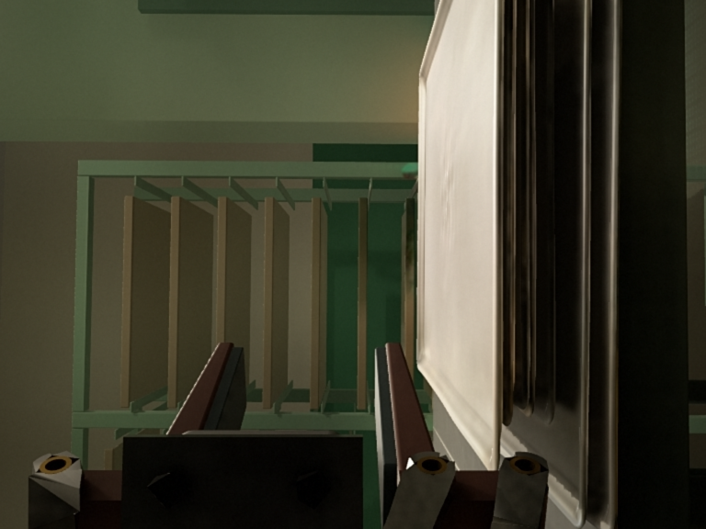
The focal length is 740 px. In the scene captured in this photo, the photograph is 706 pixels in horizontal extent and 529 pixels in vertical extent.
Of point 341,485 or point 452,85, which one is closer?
point 341,485

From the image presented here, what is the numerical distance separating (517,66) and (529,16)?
35 millimetres

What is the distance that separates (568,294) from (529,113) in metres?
0.109

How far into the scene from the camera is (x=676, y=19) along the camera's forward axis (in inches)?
15.57

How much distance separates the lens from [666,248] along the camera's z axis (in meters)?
0.390

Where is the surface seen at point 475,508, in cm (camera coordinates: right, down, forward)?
(2.4, 4.7, 14.4)

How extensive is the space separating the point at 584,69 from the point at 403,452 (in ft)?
0.945

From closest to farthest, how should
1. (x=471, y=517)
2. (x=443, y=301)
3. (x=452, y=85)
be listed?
(x=471, y=517) < (x=452, y=85) < (x=443, y=301)

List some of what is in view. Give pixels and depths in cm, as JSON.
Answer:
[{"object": "silver baking tray", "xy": [472, 160], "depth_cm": 47.5}]

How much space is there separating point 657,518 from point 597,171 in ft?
0.608

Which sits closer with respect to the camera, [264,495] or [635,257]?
[264,495]

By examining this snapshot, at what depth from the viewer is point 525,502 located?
0.447 feet

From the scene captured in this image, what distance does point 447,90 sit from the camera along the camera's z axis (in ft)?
1.997

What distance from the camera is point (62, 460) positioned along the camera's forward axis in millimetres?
149

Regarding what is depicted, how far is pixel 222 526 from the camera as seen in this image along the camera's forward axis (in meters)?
0.083

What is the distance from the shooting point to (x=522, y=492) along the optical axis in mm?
139

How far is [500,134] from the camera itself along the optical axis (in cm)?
37.0

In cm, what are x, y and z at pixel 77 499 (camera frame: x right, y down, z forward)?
(-5.2, 4.4, 14.0)
